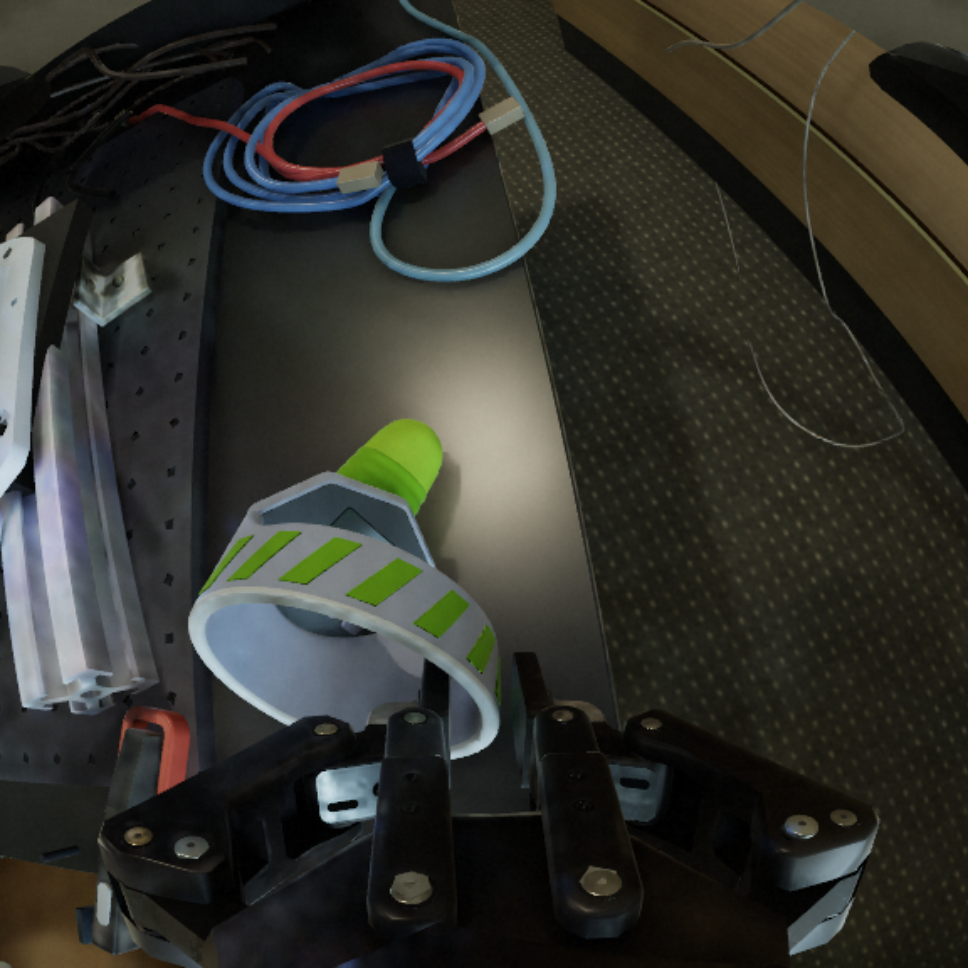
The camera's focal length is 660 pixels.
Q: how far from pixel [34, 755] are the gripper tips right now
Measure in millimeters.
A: approximately 235 millimeters
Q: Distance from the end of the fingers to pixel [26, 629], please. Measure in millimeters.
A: approximately 184 millimeters
